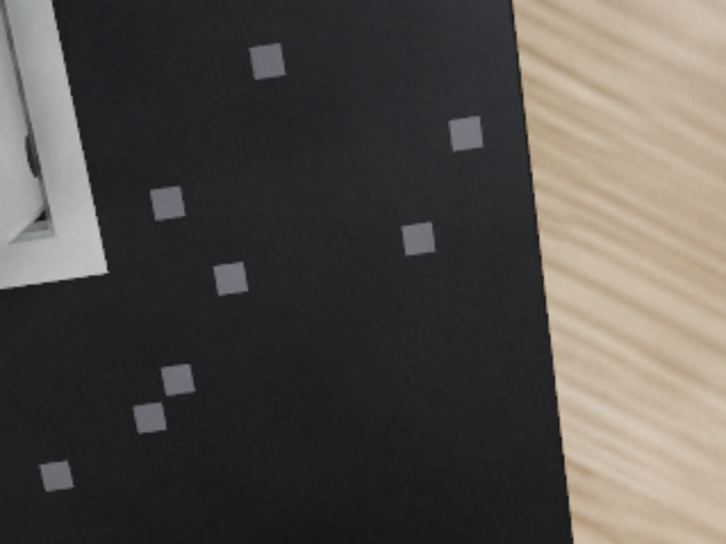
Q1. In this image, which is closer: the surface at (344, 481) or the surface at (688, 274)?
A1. the surface at (344, 481)

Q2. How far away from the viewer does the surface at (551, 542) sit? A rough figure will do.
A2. 13 centimetres

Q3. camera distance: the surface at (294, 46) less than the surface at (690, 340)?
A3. yes

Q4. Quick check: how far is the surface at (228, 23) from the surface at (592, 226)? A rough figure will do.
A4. 14 centimetres

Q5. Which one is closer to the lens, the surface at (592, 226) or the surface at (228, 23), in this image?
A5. the surface at (228, 23)

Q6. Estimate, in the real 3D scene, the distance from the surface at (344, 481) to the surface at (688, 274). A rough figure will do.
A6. 13 centimetres

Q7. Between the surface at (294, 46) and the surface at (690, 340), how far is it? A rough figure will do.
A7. 15 centimetres

